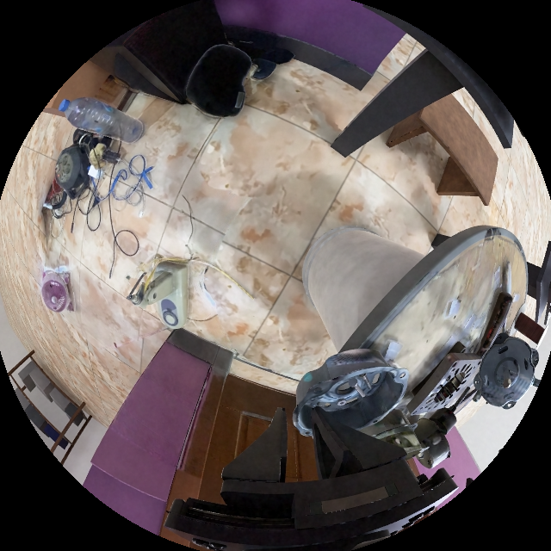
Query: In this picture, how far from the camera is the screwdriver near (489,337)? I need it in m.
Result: 0.117
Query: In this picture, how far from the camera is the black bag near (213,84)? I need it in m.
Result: 0.334
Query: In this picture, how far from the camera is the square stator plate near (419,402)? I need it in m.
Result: 0.125
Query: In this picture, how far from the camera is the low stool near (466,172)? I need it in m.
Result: 0.283
